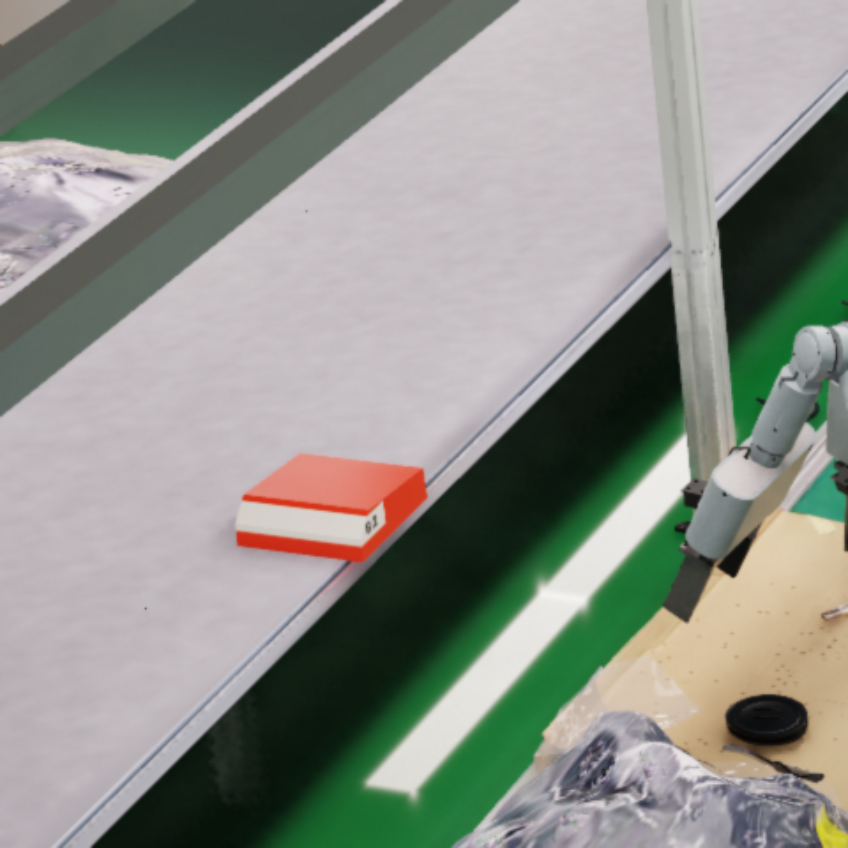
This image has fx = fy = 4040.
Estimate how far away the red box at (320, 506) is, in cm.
372.4
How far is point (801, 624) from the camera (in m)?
4.280
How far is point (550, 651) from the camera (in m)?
4.307
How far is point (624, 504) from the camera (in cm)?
460.3
